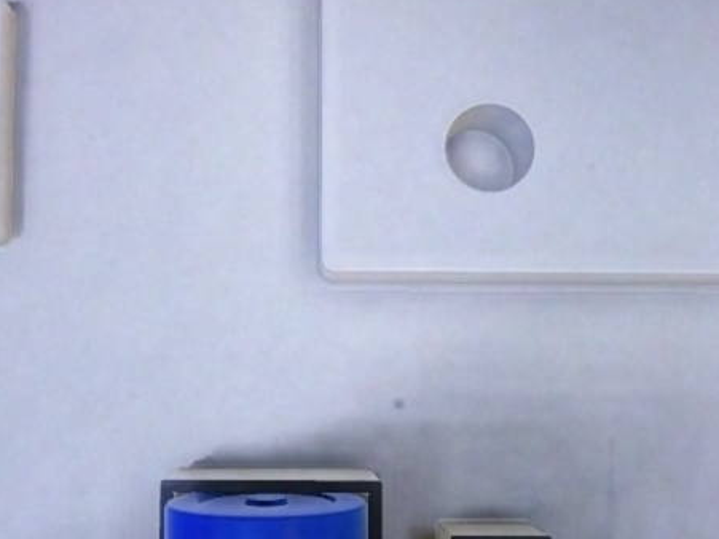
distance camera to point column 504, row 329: 0.151 metres.
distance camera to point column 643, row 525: 0.146 metres.
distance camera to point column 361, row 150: 0.141 metres.
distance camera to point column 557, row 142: 0.145 metres.
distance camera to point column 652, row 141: 0.146 metres.
